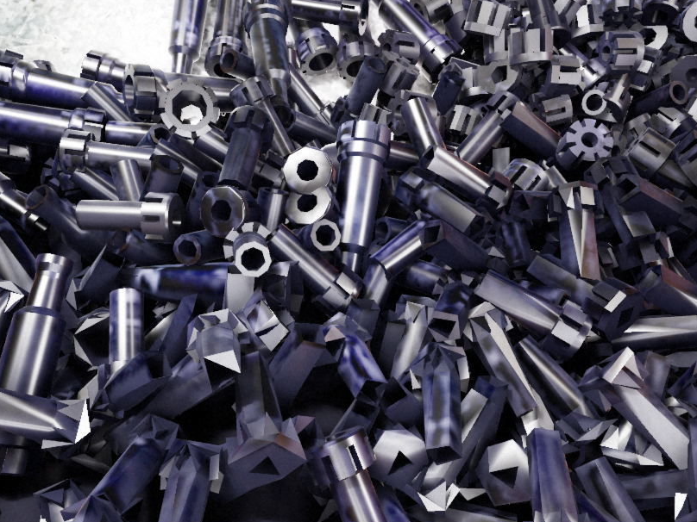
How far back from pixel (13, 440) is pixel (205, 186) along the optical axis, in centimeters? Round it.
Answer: Relative to pixel (13, 440), pixel (205, 186) is further back by 4cm.
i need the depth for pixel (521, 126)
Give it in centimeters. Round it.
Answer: The range from the camera to pixel (521, 126) is 28cm.
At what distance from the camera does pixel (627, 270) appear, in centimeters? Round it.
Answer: Pixel (627, 270) appears at a camera distance of 25cm.
